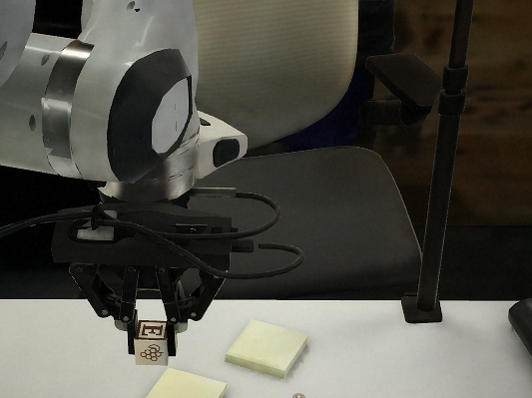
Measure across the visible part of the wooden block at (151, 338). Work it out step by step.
Real size ≈ 4.0 cm
Endpoints: (151, 320), (151, 364)
Size in pixels = 364 − 320 = 44 px
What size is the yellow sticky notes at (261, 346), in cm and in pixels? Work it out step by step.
Real size ≈ 7.9 cm
Endpoints: (236, 339), (297, 357)
Size in pixels = √((297 − 236)² + (357 − 339)²) = 64 px
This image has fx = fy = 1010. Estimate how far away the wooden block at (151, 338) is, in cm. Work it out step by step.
Distance = focal length × real size ÷ size in pixels = 1010 × 4.0 ÷ 44 = 91.8 cm
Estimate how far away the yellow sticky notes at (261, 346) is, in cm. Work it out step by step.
Distance = focal length × real size ÷ size in pixels = 1010 × 7.9 ÷ 64 = 124.7 cm
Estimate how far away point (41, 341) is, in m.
1.237
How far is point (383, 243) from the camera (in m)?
1.852
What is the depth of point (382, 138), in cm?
279.6
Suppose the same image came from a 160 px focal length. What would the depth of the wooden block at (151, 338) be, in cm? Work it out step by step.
Distance = focal length × real size ÷ size in pixels = 160 × 4.0 ÷ 44 = 14.5 cm
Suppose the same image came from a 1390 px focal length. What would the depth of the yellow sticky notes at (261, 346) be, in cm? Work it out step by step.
Distance = focal length × real size ÷ size in pixels = 1390 × 7.9 ÷ 64 = 171.6 cm
